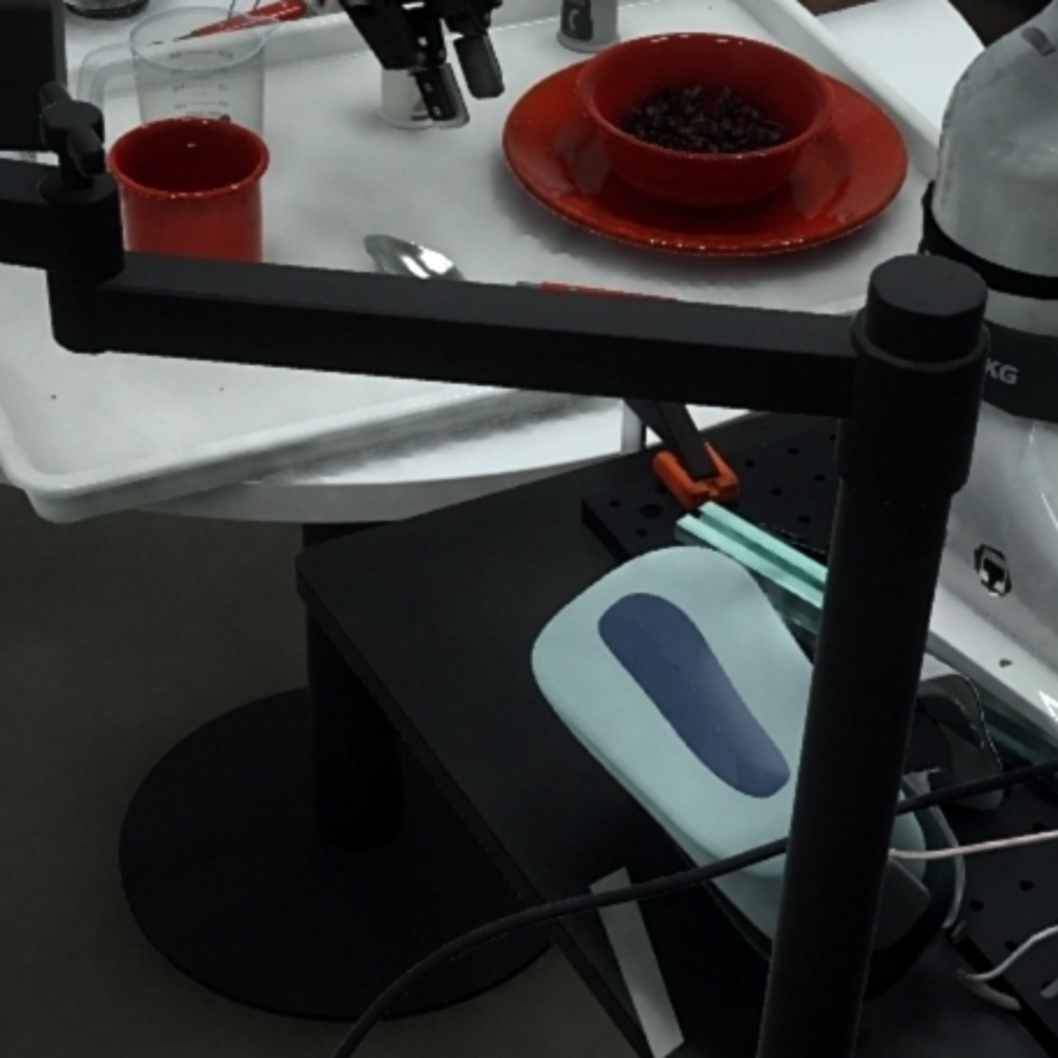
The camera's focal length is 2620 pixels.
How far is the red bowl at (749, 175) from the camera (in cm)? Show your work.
Real size ≈ 15.2 cm
Edges: (588, 119), (832, 119)
Apparent size = 832 − 588 = 244 px
Distance = focal length × real size / apparent size = 2620 × 15.2 / 244 = 163.2 cm
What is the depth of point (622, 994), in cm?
104.3
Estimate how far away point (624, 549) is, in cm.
124.9
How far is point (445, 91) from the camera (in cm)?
148.9
